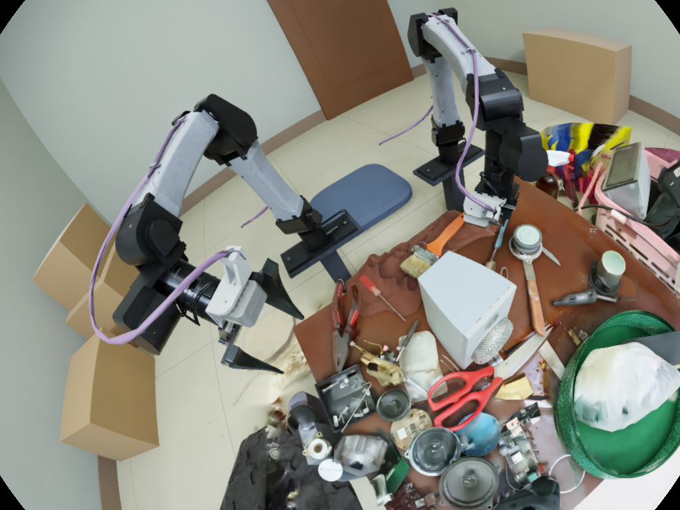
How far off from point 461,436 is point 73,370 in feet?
4.469

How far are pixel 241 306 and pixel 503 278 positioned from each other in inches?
12.67

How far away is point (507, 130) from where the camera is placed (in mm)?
320

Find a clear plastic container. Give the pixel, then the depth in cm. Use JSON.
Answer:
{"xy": [350, 454], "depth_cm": 36.9}

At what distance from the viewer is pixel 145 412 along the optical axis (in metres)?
0.756

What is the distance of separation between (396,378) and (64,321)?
153.7 centimetres

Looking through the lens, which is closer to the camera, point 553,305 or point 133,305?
point 133,305

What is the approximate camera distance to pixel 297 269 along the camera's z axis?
2.316ft

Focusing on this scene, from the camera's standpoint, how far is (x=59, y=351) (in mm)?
760

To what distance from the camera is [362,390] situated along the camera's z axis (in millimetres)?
456

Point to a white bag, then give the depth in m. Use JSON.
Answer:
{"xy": [619, 390], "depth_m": 0.199}

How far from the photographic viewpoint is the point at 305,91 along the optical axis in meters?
1.775

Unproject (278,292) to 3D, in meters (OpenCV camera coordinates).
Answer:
(-0.082, 0.050, 0.365)

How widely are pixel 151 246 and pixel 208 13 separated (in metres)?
1.892

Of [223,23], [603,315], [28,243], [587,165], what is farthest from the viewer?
[223,23]

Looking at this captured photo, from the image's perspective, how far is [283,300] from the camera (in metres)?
0.380

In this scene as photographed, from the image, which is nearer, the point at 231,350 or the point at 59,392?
the point at 231,350

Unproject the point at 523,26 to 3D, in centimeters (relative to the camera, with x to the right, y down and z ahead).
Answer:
(126.0, -157.0, 115.5)

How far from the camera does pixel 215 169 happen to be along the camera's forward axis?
72.45 inches

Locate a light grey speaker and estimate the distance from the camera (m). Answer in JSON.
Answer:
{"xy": [456, 280], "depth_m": 0.357}
